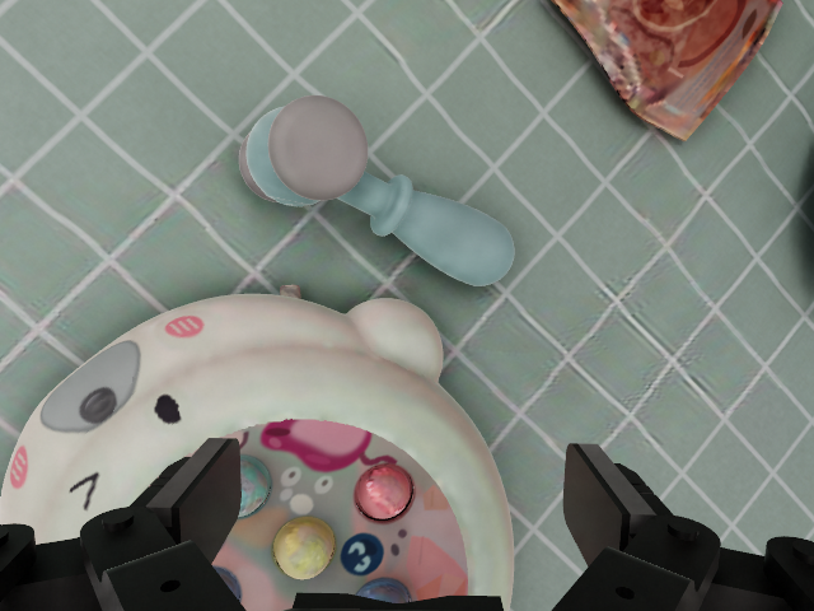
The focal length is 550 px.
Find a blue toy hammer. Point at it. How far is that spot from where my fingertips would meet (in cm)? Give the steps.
Where the fingertips would meet: at (403, 465), depth: about 14.9 cm
Blue toy hammer: at (303, 163), depth: about 17.5 cm
Forward = object depth - fingertip depth = 17.5 - 14.9 = 2.6 cm
Right of the fingertips: about -3.2 cm
Down from the fingertips: about -8.9 cm
Distance = sqrt(forward^2 + right^2 + down^2) = sqrt(2.6^2 + (-3.2)^2 + (-8.9)^2) = 9.8 cm
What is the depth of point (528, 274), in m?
0.274
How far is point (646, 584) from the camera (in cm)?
7.6
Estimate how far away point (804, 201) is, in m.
0.307
